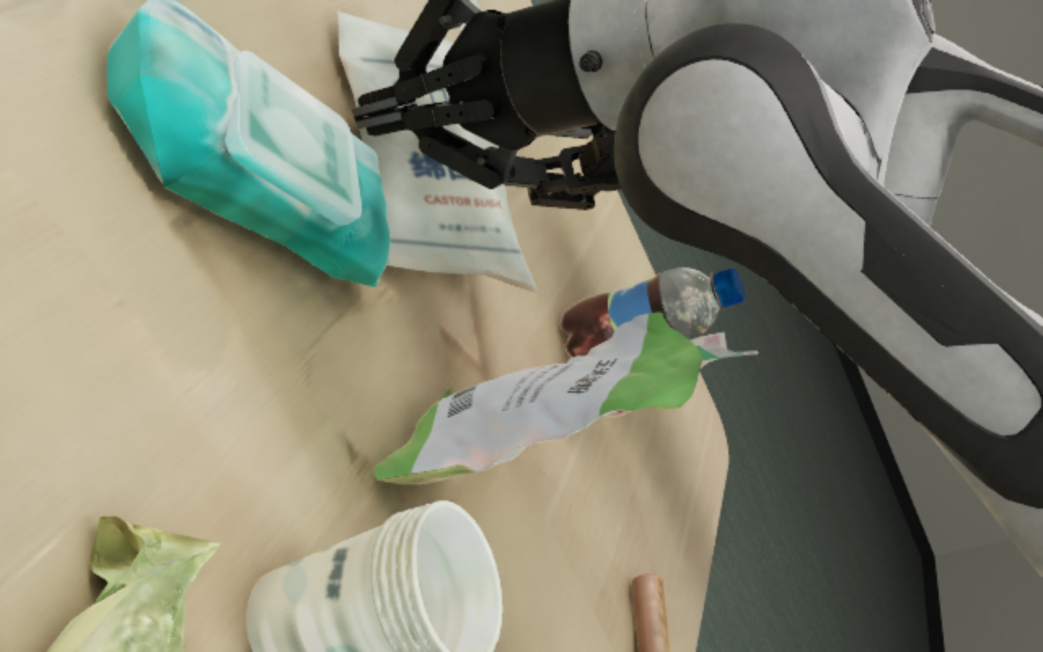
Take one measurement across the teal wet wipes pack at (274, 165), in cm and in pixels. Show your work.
Actual size ≈ 18.8 cm
Endpoints: (109, 49), (389, 247)
Size in the image = √((389 − 109)² + (247 − 49)²) = 343 px
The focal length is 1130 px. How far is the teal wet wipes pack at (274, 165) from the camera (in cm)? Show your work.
Depth = focal length × actual size / size in the image = 1130 × 18.8 / 343 = 61.9 cm
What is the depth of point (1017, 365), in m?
0.447
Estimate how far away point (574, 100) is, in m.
0.632
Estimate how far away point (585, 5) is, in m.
0.610
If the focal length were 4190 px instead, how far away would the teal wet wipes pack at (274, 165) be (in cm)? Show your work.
Depth = focal length × actual size / size in the image = 4190 × 18.8 / 343 = 229.7 cm
